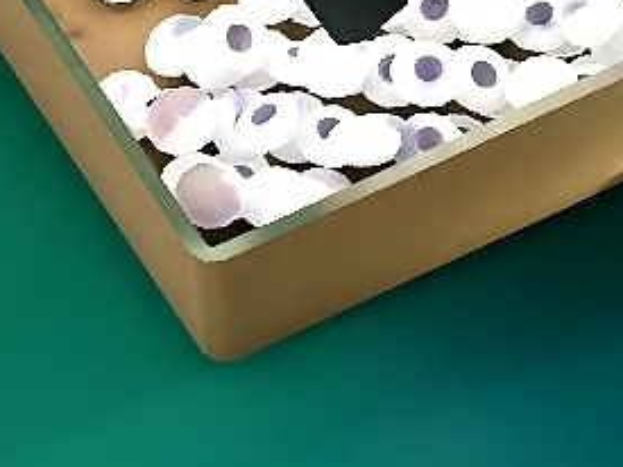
If I'm looking through this camera, how far away is the spot at pixel (180, 55) in m? Digits only.
1.54
How far is the spot at pixel (5, 413) from where the picture was taken in m? Digits only.
1.52
Camera distance of the spot at pixel (612, 100) in m? Digits only.
1.50
How far away from the viewer does the spot at pixel (191, 218) sit in m? Digits only.
1.50
Need depth of the spot at pixel (549, 325) from the camera. (Unit: m) Digits only.
1.52
Measure how far the spot at pixel (313, 266) and the spot at pixel (549, 325) are from each other. (Unit: m) Digits only.
0.07
